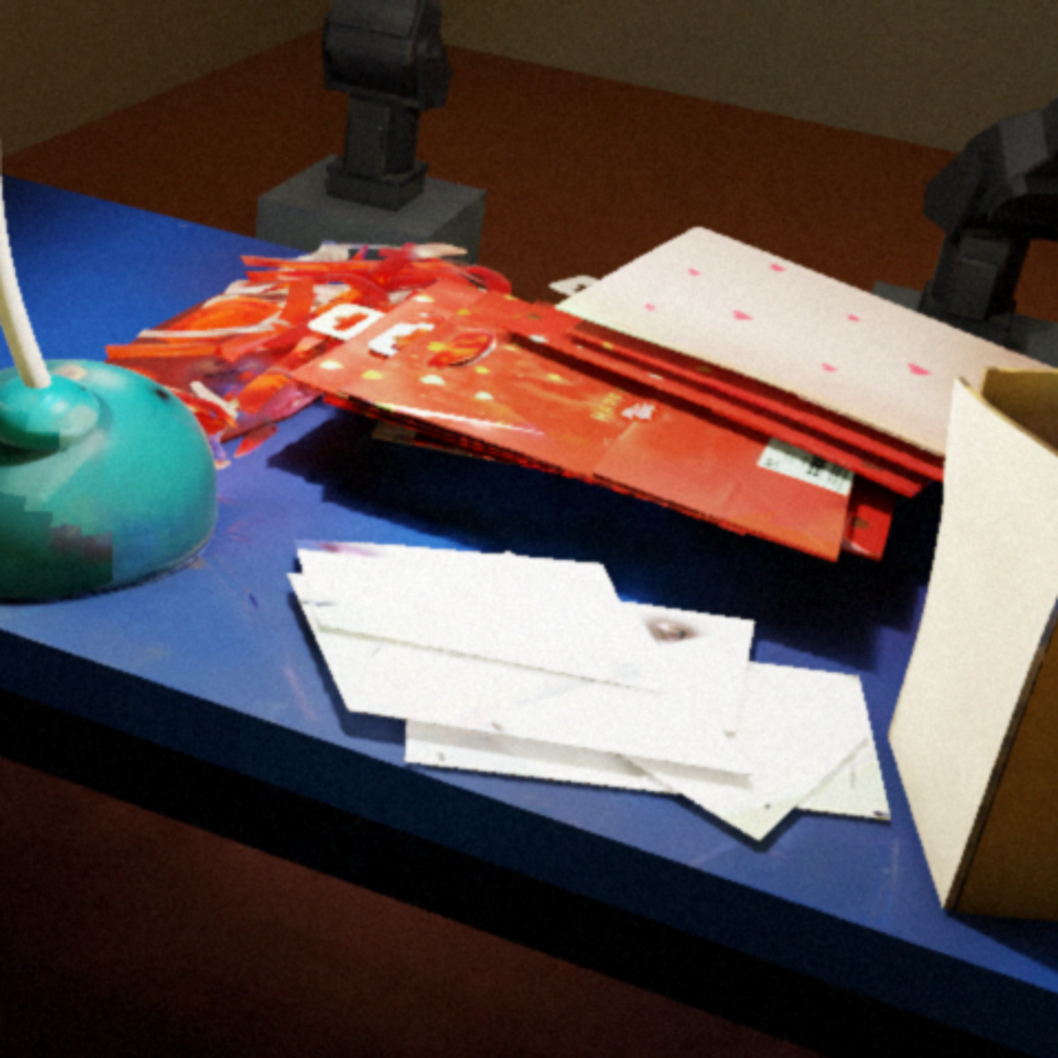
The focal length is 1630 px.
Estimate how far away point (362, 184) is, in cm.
126.6
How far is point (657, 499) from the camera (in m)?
0.769
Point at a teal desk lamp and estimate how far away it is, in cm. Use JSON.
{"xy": [117, 483], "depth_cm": 73.4}
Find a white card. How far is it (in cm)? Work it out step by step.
Position in the image: (571, 605)
Edges: (299, 564), (632, 629)
Apparent size = sqrt((632 - 299)^2 + (629 - 564)^2) = 339 px
Real size: about 15.8 cm
Distance = focal length * real size / apparent size = 1630 * 15.8 / 339 = 76.0 cm
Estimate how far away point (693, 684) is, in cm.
72.6
